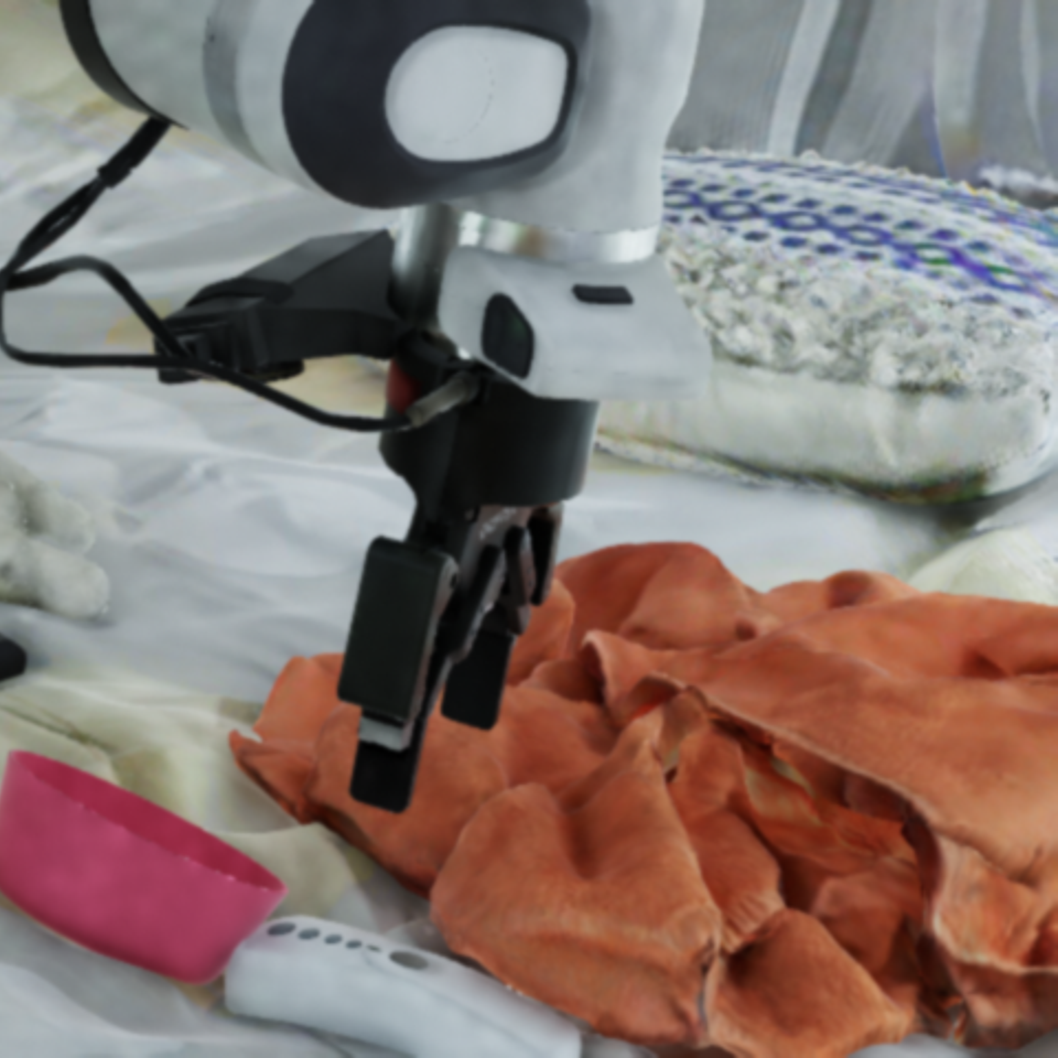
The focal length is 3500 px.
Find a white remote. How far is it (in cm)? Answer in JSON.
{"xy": [331, 984], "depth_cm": 129.6}
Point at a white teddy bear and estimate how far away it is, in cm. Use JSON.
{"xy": [3, 538], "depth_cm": 170.9}
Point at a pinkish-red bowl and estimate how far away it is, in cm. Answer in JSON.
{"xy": [139, 860], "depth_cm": 127.7}
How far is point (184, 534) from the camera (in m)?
1.832
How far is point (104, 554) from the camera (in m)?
1.804
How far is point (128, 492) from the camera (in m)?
1.847
